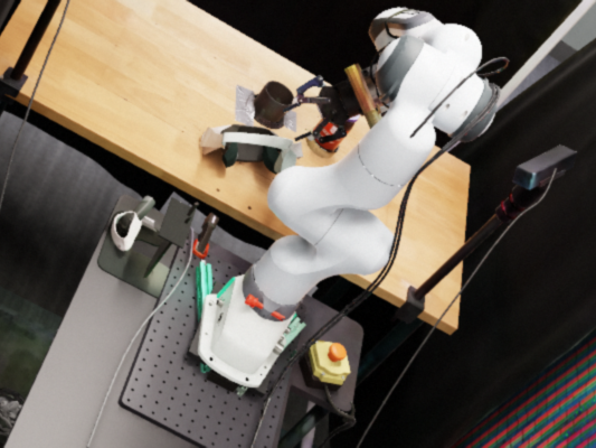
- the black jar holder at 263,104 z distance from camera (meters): 2.95
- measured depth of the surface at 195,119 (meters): 2.85
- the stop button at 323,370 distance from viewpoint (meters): 2.52
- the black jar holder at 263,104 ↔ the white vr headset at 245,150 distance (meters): 0.17
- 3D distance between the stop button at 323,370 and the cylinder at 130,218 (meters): 0.49
